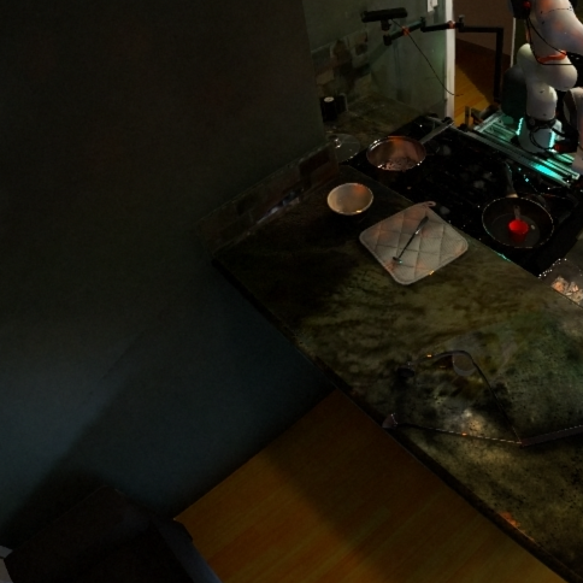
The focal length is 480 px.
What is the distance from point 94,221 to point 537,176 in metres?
1.27

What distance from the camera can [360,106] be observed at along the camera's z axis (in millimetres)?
1841

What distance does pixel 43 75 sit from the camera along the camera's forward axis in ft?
2.30

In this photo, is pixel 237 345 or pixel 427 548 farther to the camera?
pixel 427 548

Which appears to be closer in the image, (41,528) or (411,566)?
(41,528)

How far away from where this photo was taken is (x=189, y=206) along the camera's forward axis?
3.527 feet

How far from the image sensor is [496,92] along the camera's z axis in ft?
6.15

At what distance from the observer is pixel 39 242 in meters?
0.88

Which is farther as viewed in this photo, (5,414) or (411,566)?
(411,566)

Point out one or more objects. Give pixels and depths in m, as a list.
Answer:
- grate (457, 213): 1.299 m
- white pot holder (436, 239): 1.086 m
- frying pan (536, 213): 1.203 m

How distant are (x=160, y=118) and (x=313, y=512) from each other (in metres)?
1.55

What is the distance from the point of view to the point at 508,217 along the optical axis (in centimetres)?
123.6

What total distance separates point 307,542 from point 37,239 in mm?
1475

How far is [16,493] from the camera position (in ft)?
3.94

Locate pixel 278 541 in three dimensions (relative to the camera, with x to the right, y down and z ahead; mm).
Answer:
(-69, 994, 1730)

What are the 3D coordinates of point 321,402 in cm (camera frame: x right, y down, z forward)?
(12.5, 49.4, 207.8)

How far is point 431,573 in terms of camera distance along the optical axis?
5.005 feet

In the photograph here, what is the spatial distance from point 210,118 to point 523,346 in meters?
0.81
